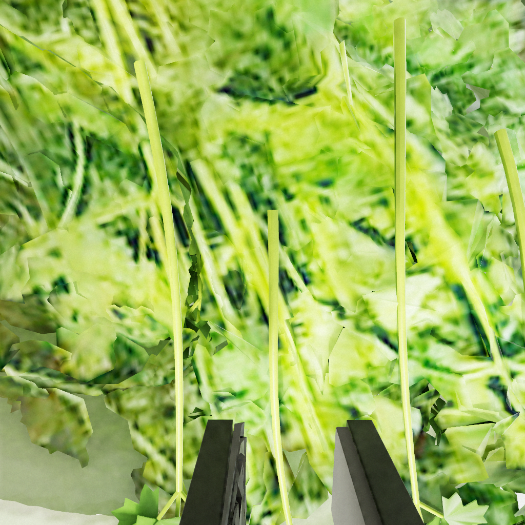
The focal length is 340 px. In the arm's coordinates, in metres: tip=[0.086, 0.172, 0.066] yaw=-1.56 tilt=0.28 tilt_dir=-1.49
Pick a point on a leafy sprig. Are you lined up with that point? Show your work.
Leafy sprig: at (273, 329)
Spot straight below the gripper: (247, 377)
Gap right in the image ≈ 0.009 m
Gap up in the image ≈ 0.021 m
Image right, in the arm's axes = (cos(yaw), sin(yaw)) = (cos(-1.56), sin(-1.56)) = (0.011, -1.000)
Image up, in the arm's axes = (-sin(yaw), cos(yaw)) = (1.000, 0.011)
Move = gap right × image right + gap up × image up = 0.009 × (0.011, -1.000) + 0.021 × (1.000, 0.011) = (0.021, -0.009) m
New position = tip + move = (0.086, 0.172) + (0.021, -0.009) = (0.107, 0.163) m
Length of the move = √(0.021² + (-0.009)²) = 0.023 m
Lined up (within 0.02 m)? 0.023 ≥ 0.02, so no
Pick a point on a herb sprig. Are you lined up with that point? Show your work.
Herb sprig: at (471, 513)
Spot straight below the gripper: (247, 377)
Gap right in the image ≈ 0.076 m
Gap up in the image ≈ -0.046 m
Image right, in the arm's axes = (cos(yaw), sin(yaw)) = (cos(-1.56), sin(-1.56)) = (0.011, -1.000)
Image up, in the arm's axes = (-sin(yaw), cos(yaw)) = (1.000, 0.011)
Move = gap right × image right + gap up × image up = 0.076 × (0.011, -1.000) + (-0.046) × (1.000, 0.011) = (-0.045, -0.077) m
New position = tip + move = (0.086, 0.172) + (-0.045, -0.077) = (0.041, 0.095) m
Length of the move = √((-0.045)² + (-0.077)²) = 0.089 m
Lined up (within 0.02 m)? 0.089 ≥ 0.02, so no
